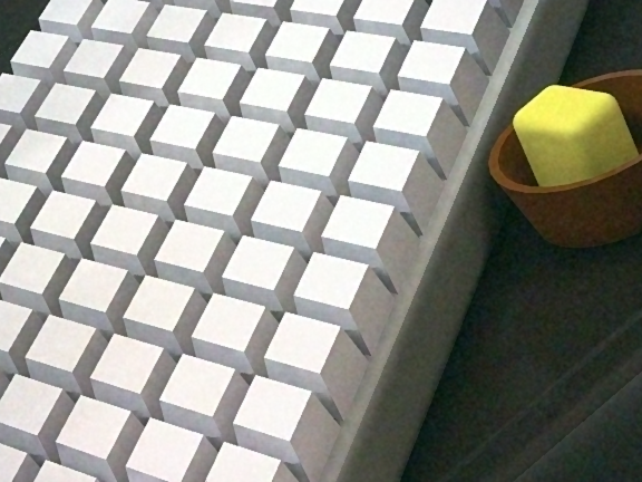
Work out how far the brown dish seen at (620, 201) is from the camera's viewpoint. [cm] 58.7 centimetres.
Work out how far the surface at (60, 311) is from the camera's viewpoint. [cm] 61.5 centimetres.
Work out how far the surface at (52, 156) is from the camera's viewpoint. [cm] 66.4 centimetres.
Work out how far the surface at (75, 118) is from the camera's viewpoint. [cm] 67.6 centimetres.
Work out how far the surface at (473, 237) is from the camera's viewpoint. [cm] 60.0 centimetres.
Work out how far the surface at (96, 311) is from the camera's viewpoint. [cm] 59.7 centimetres.
